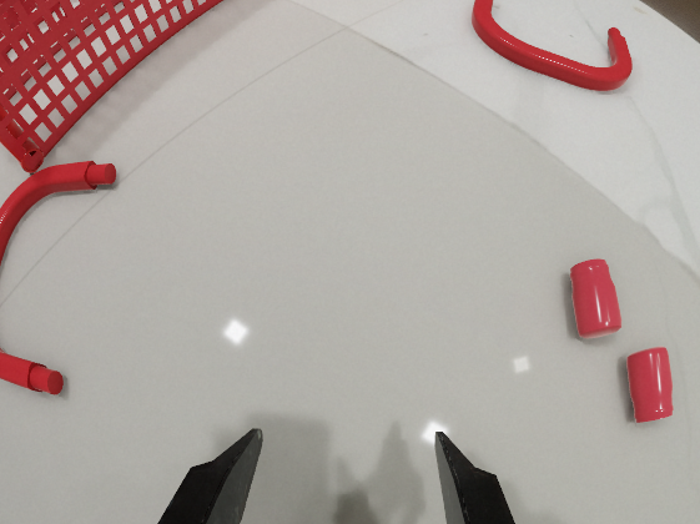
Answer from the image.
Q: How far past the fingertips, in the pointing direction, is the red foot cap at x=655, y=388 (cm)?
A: 3.2 centimetres
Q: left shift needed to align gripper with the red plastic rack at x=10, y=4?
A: yep
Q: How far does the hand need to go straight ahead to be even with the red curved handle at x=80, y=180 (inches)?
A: 4.7 inches
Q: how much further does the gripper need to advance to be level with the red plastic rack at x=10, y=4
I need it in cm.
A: 6.8 centimetres
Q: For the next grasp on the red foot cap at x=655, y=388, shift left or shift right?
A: right
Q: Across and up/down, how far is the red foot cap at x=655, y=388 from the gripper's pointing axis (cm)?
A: right: 16.6 centimetres, down: 1.6 centimetres
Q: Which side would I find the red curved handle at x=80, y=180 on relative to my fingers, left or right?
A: left
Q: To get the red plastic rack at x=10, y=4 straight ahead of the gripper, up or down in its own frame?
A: up
